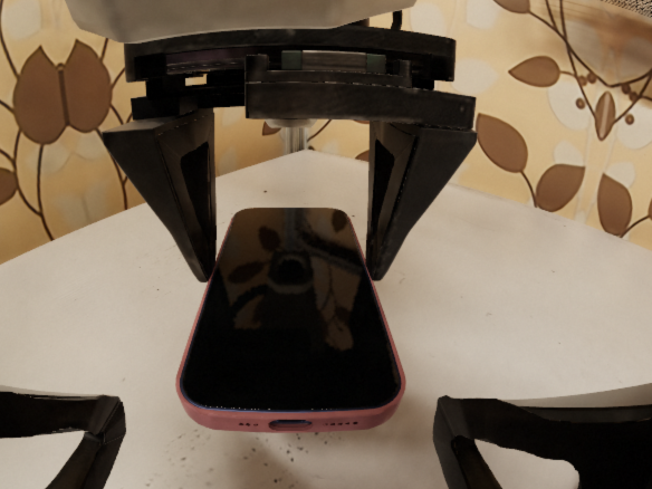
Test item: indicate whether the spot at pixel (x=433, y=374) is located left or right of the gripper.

right

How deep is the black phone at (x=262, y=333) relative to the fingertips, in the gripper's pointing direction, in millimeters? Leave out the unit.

31

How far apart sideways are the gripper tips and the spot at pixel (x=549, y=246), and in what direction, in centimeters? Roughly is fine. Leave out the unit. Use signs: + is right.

31

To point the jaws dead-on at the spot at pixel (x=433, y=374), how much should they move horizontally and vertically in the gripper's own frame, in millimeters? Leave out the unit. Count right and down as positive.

(93, 29)

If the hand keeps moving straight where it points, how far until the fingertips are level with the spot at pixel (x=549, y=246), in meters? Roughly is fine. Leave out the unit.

0.23

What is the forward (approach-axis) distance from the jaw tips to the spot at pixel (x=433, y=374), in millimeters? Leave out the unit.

102

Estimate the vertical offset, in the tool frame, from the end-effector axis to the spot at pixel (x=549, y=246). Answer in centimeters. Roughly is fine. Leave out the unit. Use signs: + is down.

-5

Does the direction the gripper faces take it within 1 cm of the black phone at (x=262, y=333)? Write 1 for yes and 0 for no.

0

